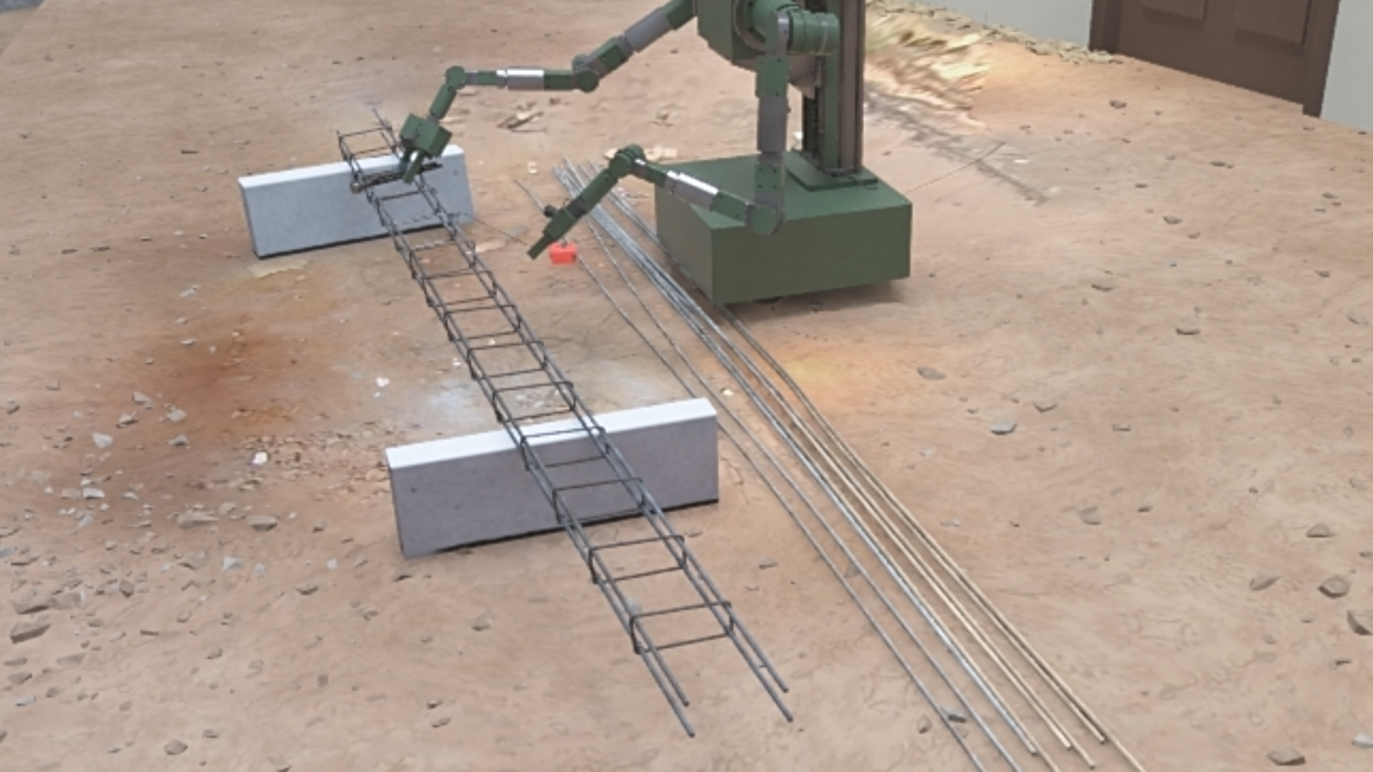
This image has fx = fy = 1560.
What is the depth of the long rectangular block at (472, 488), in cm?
289.3
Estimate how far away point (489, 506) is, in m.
2.830
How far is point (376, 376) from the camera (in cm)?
350.7
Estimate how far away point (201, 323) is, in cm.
377.7
